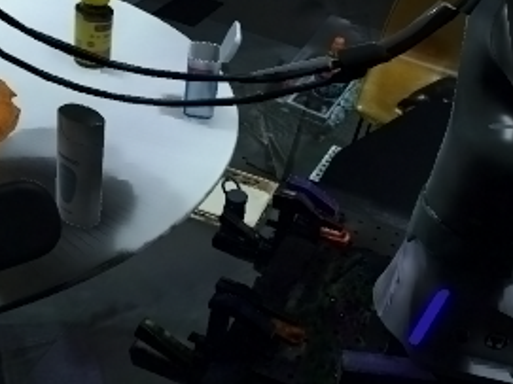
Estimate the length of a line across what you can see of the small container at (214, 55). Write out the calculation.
Actual span: about 7.3 cm
Edges: (187, 65), (240, 41)
Span in pixels = sqrt((240 - 187)^2 + (65 - 41)^2) = 58 px
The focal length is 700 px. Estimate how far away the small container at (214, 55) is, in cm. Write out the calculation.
Distance from the camera = focal length * actual span / span in pixels = 700 * 7.3 / 58 = 88.1 cm
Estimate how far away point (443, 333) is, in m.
0.691
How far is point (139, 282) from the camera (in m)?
2.065
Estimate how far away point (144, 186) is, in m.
0.763
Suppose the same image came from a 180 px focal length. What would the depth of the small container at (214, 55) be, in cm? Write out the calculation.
Distance from the camera = focal length * actual span / span in pixels = 180 * 7.3 / 58 = 22.7 cm
